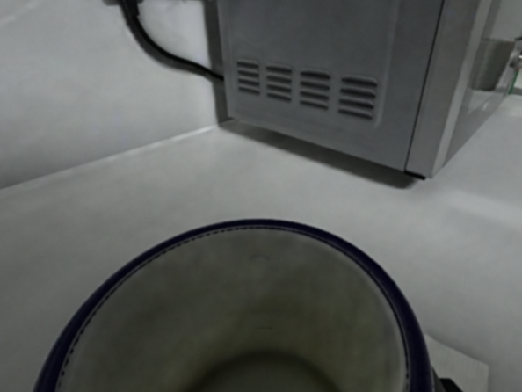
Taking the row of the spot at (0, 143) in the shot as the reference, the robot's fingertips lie below it.
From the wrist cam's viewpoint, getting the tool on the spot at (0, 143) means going up.
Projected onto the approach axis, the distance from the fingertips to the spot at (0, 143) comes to 19.7 centimeters.
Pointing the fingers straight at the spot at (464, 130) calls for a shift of 20.0 centimeters right and 3.7 centimeters up.
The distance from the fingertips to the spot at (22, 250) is 22.3 centimeters.
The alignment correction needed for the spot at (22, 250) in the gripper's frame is 18.8 centimeters left and 3.2 centimeters down.
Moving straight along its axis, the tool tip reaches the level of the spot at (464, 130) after 25.1 centimeters.
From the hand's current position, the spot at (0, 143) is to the left.
